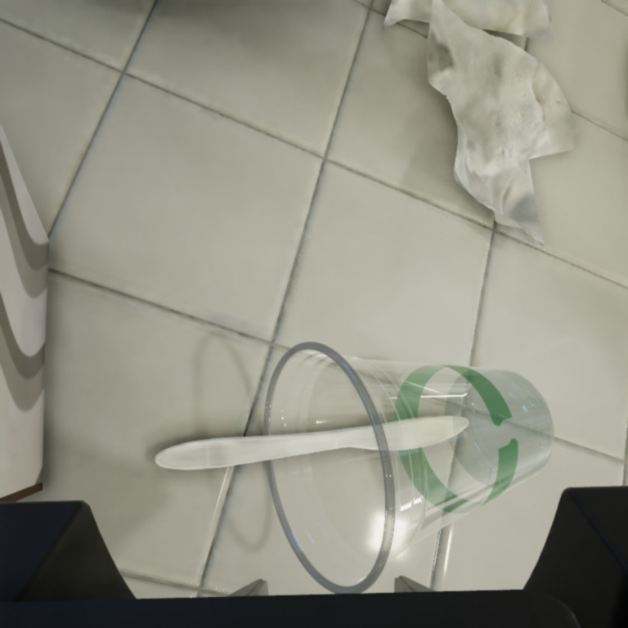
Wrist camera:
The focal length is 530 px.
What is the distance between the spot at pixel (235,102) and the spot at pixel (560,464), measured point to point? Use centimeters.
26.8 centimetres.
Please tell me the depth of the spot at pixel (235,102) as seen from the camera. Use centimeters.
28.4 centimetres.
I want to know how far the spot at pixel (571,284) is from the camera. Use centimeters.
32.9 centimetres.
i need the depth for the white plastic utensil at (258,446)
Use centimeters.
23.8 centimetres.
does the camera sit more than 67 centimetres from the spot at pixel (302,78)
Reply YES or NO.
NO.
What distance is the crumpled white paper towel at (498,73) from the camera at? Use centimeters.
33.4 centimetres.
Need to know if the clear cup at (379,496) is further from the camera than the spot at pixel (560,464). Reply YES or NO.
NO.
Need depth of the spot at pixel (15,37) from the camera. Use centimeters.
25.5 centimetres.
